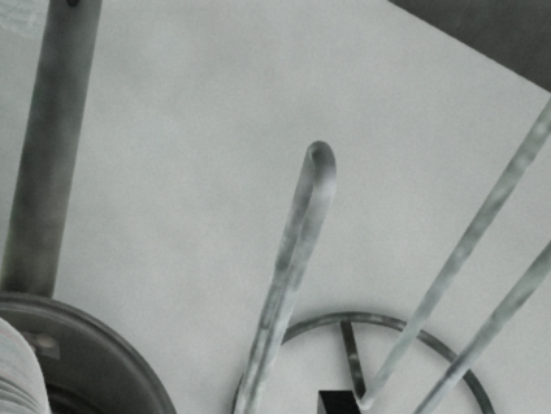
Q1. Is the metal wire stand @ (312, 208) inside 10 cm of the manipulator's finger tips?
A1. yes

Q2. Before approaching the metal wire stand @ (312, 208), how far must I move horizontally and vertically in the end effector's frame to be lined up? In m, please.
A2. It's 0.045 m right and 0.036 m up.

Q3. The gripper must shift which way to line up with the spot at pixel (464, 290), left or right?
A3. I'm going with right.

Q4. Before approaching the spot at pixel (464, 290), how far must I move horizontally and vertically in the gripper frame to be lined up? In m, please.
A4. Move 0.163 m right and 0.076 m down.

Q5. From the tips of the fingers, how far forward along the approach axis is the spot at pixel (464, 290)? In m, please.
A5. 0.258 m forward.

